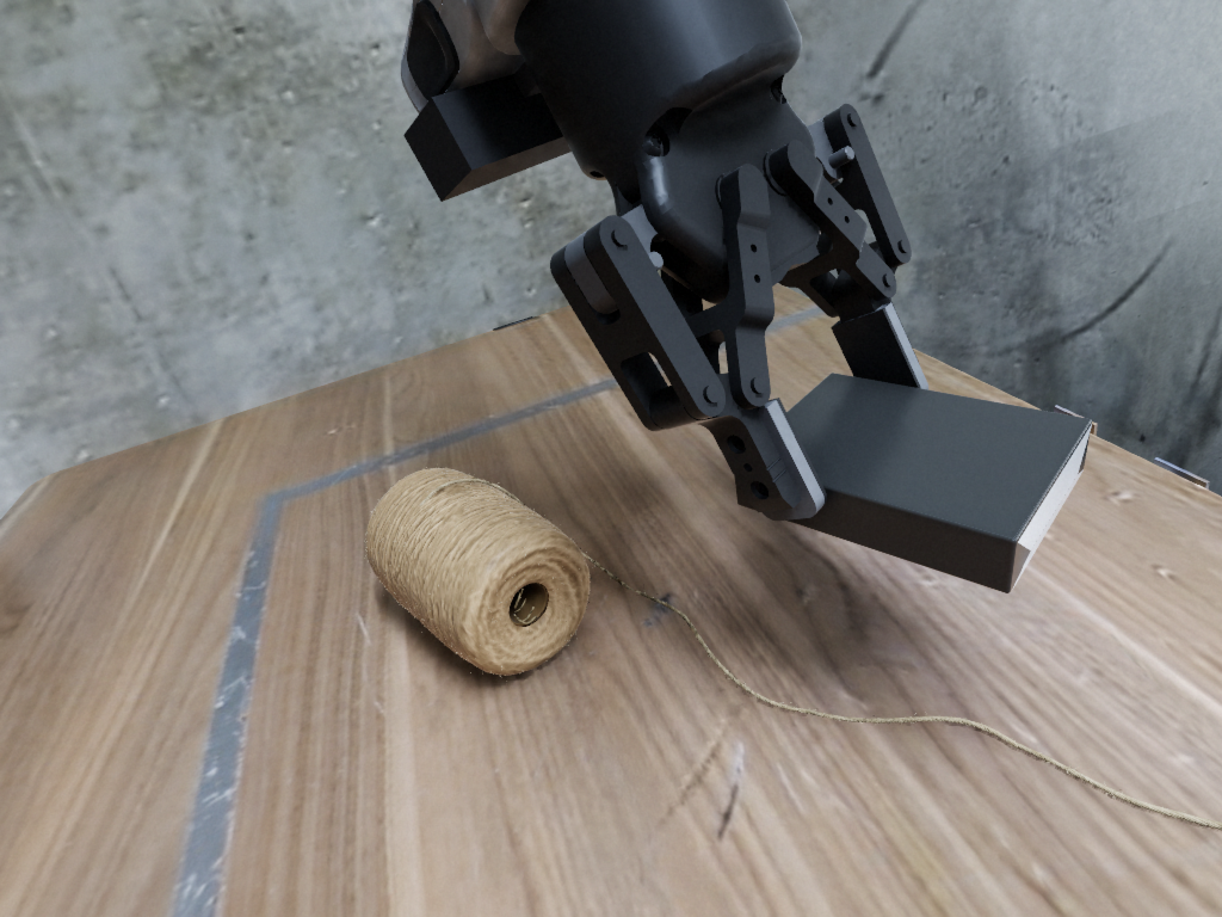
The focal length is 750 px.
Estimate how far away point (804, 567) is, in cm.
36.3
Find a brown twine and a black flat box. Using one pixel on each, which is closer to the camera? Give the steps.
Brown twine: pixel (438, 570), depth ≈ 32.2 cm
Black flat box: pixel (934, 482), depth ≈ 21.7 cm
Comparison: 21.7 < 32.2
Answer: black flat box
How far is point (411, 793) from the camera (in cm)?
30.2
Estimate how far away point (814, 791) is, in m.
0.264
